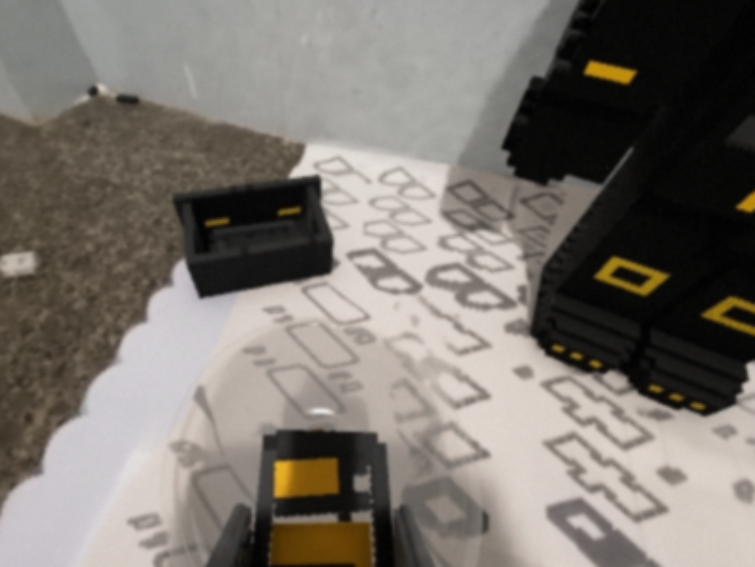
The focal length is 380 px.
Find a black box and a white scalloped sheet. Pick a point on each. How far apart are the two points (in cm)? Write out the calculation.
Black box: pixel (207, 275), depth ≈ 28.3 cm
White scalloped sheet: pixel (177, 329), depth ≈ 28.5 cm
Offset across the image ≈ 4.7 cm
Depth offset = 28.5 - 28.3 = 0.2 cm
Total distance = √(offset across the image² + depth offset²) = √(4.7² + 0.2²) = 4.7 cm
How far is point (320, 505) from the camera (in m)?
0.150
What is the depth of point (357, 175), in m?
0.408
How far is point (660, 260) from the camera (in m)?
0.227
